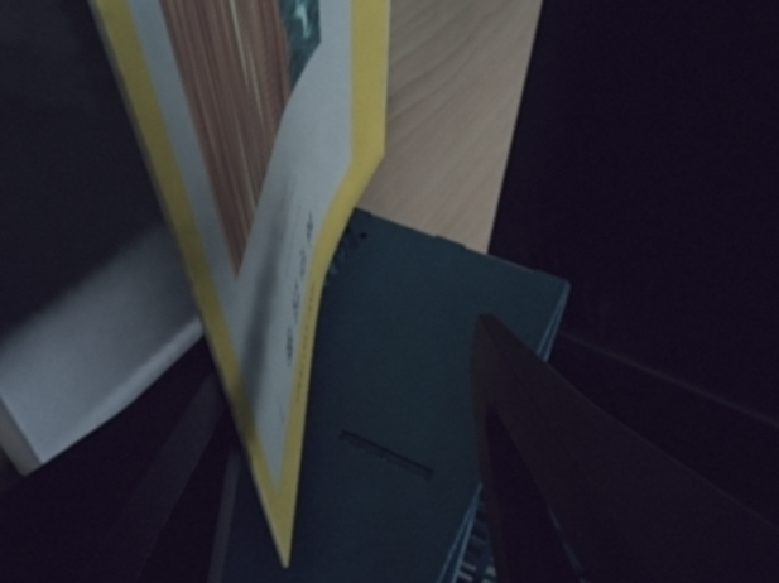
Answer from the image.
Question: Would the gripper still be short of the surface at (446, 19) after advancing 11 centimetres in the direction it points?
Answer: yes

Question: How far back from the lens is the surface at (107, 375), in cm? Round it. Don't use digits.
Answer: fourteen centimetres

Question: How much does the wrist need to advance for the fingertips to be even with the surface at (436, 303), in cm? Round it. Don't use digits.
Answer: seven centimetres

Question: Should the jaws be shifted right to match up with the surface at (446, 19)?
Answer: yes

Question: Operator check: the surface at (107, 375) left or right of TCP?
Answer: left

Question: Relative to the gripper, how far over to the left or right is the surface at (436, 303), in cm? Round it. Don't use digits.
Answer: two centimetres to the right

